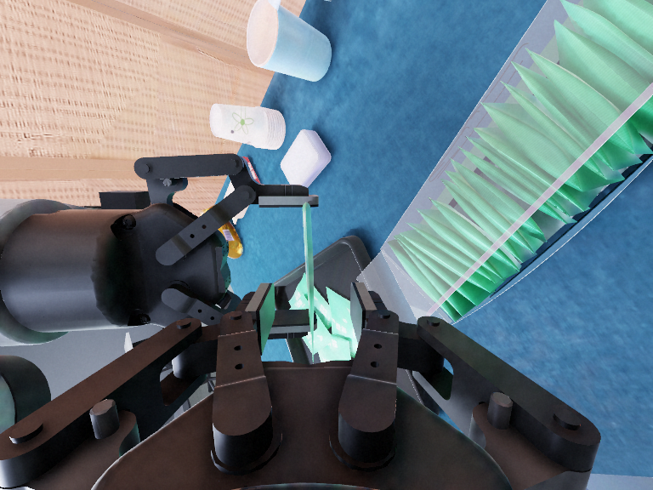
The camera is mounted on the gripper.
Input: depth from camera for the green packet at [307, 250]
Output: 146 millimeters
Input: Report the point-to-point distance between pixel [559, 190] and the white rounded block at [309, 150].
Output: 330 millimeters
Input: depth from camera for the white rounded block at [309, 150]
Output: 435 millimeters
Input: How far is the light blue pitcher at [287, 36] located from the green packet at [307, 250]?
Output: 347 millimeters
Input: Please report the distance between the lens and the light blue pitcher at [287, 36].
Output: 356 millimeters
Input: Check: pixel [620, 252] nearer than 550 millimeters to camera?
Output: yes
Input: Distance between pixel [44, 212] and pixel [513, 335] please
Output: 408 millimeters
